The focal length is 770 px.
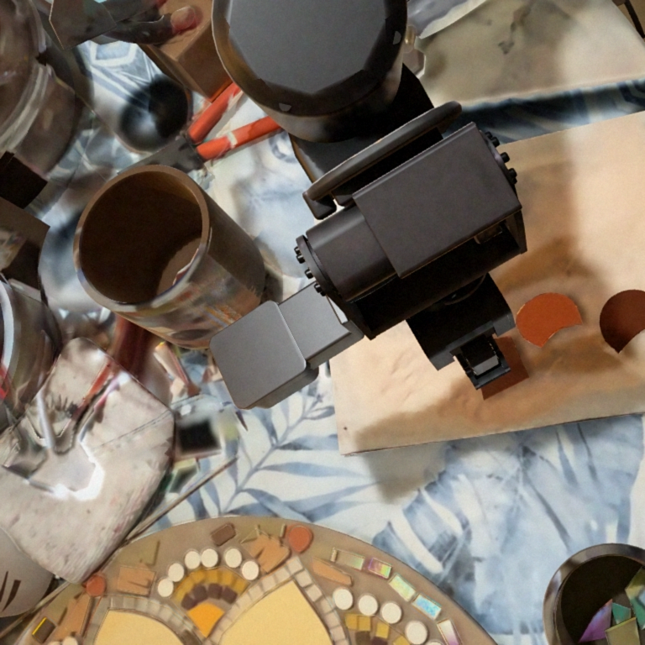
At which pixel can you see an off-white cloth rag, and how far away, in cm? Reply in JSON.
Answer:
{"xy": [100, 485], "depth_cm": 62.4}

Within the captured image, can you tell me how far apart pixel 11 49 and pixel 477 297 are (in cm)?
47.2

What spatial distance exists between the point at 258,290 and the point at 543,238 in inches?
9.00

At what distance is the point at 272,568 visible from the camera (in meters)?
0.582

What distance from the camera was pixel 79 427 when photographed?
634 mm

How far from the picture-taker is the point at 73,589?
62.7cm

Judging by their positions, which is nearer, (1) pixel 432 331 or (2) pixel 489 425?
(1) pixel 432 331

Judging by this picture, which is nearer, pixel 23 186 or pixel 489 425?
pixel 489 425

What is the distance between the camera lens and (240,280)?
1.969 ft

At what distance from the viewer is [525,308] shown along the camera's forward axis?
56.9cm

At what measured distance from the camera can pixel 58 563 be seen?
606mm

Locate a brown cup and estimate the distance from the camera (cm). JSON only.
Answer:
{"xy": [135, 223], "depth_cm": 62.7}

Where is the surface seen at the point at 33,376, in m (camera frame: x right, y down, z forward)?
(-0.246, 0.046, 0.655)

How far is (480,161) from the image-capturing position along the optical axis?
32.5 cm

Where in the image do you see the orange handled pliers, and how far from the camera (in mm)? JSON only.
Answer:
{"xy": [175, 153], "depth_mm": 686}

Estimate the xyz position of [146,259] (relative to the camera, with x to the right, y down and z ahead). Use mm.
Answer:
(-151, -54, 661)

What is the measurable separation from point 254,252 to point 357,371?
0.131m

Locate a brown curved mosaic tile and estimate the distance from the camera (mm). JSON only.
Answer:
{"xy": [615, 312], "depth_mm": 549}

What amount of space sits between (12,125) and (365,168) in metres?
0.454

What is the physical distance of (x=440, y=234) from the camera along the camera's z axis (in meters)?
0.330
